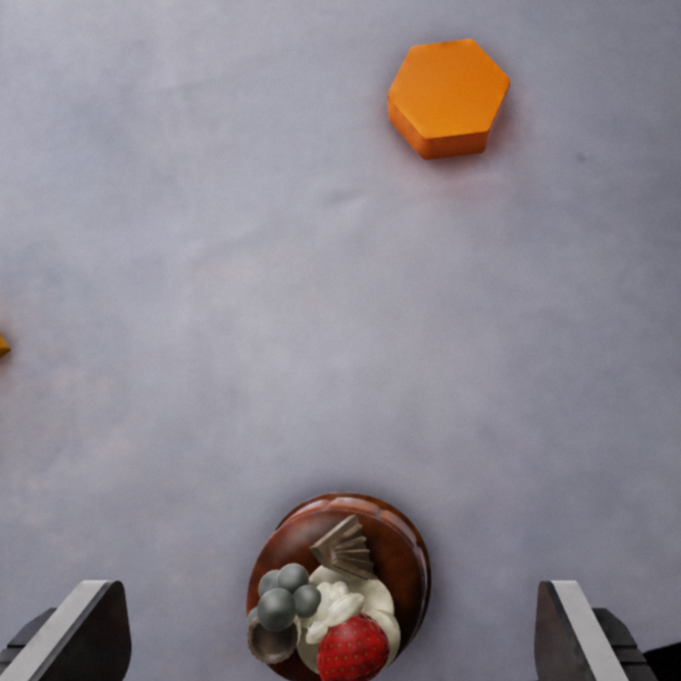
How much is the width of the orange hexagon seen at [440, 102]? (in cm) About 5 cm
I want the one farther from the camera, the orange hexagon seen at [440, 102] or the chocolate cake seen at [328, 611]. The orange hexagon
